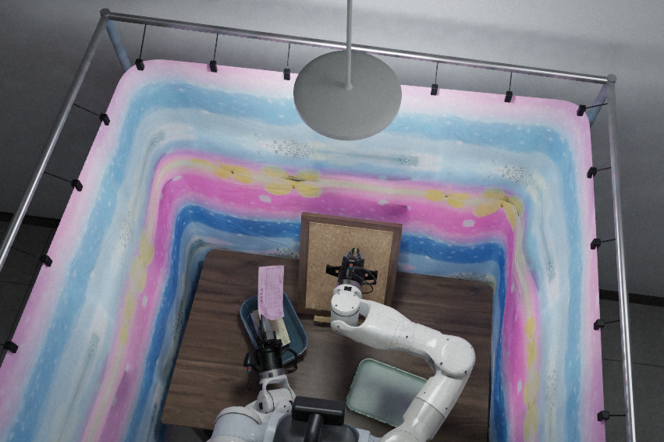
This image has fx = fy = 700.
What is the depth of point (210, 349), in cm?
227.7
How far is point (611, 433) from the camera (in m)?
2.965
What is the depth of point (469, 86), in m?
2.084
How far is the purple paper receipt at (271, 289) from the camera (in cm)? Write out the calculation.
Actual size ≈ 16.6 cm
Opposite edges: (271, 265), (271, 320)
Size in pixels = 320 - 265 = 55 px
Distance = focal length · actual size / size in pixels = 700 · 16.6 / 55 = 211.3 cm
